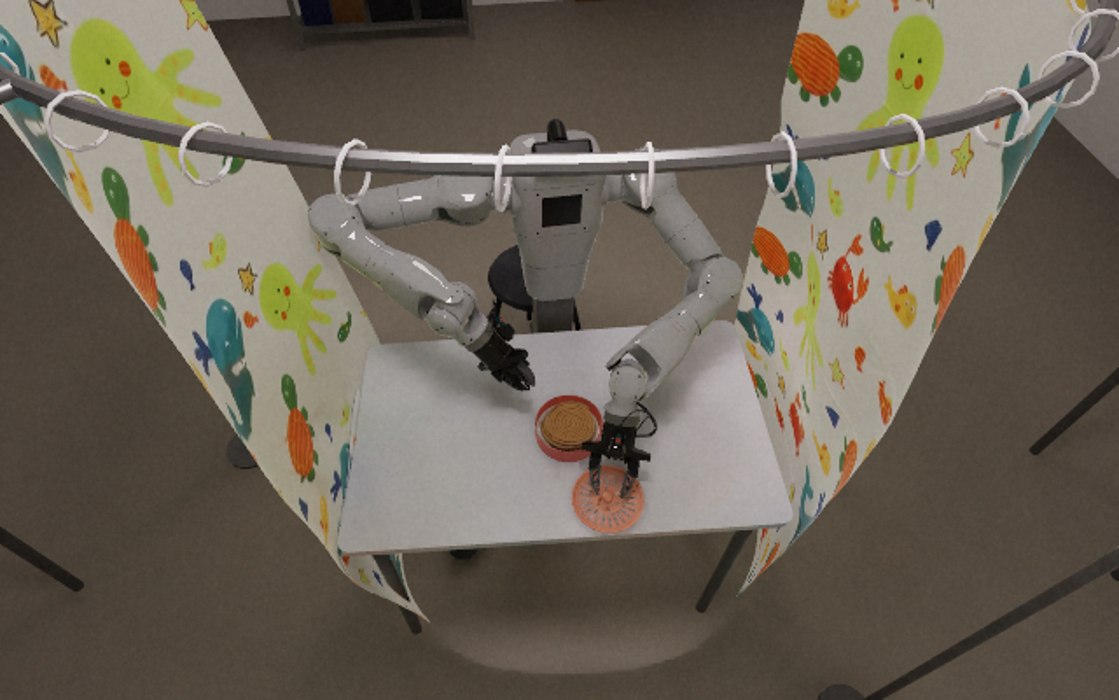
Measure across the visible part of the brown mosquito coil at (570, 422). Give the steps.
Real size ≈ 11.3 cm
Endpoints: (549, 433), (591, 413)
Size in the image = √((591 - 549)² + (433 - 413)²) = 47 px
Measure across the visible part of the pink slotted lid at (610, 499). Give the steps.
Real size ≈ 16.3 cm
Endpoints: (572, 499), (645, 499)
Size in the image = 645 - 572 = 73 px
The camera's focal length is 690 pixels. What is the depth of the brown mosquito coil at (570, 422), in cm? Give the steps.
Distance = focal length · real size / size in the image = 690 · 11.3 / 47 = 165.9 cm
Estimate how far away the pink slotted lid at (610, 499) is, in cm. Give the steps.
Distance = focal length · real size / size in the image = 690 · 16.3 / 73 = 154.1 cm
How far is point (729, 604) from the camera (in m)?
2.135
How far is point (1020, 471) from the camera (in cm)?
244.0
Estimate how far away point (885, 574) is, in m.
2.202
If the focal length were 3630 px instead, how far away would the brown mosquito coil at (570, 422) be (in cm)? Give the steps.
Distance = focal length · real size / size in the image = 3630 · 11.3 / 47 = 872.7 cm
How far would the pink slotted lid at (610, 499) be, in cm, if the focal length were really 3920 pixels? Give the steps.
Distance = focal length · real size / size in the image = 3920 · 16.3 / 73 = 875.3 cm
